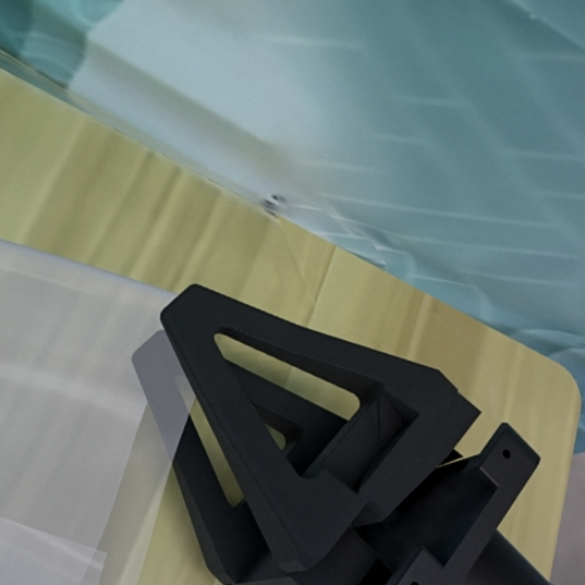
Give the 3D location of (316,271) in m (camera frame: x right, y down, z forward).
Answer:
(0.010, -0.009, 0.353)

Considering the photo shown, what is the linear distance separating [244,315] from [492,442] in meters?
0.076

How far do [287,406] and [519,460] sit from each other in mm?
87

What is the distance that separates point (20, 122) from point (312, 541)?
0.213 m

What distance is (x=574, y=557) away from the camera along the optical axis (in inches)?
49.02

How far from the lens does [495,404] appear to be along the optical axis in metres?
0.367

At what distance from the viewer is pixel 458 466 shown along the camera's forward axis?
0.245m

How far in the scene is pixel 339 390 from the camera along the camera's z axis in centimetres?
33.8

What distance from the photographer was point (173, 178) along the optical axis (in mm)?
341

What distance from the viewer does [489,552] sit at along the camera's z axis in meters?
0.228

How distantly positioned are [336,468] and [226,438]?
0.030m

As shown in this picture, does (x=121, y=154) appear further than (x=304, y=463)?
Yes

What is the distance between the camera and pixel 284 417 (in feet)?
0.893

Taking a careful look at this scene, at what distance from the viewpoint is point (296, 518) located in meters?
0.196

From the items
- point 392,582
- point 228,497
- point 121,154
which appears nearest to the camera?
point 392,582

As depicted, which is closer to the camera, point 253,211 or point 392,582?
point 392,582

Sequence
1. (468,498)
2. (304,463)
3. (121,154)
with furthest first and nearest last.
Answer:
(121,154) > (304,463) > (468,498)

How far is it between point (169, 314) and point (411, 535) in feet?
0.307

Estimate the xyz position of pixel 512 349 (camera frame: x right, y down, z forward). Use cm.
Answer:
(10.5, 2.7, 38.2)

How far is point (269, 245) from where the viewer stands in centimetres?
34.8

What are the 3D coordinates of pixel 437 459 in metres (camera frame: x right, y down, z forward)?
(0.039, 0.045, 0.214)

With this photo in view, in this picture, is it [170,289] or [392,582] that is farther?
[170,289]

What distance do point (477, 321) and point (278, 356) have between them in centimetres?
17.5
